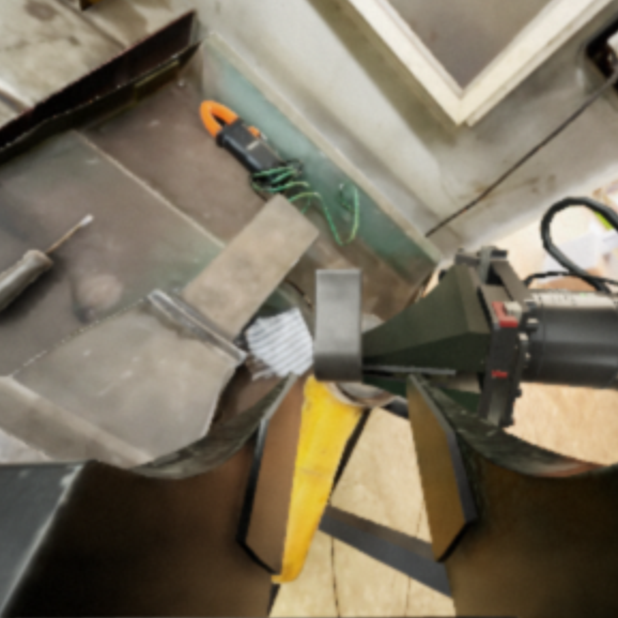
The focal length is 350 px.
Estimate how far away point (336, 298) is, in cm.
15.9
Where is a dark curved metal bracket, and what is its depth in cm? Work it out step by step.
Pixel: (345, 349)
Edges: (336, 382), (338, 269)
Apparent span = √((338 − 336)² + (382 − 269)²) = 113 px
Physical span ≈ 5.2 cm
Distance = focal length × physical span / apparent span = 350 × 5.2 / 113 = 16.1 cm
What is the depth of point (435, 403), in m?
0.10
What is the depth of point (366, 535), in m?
0.67
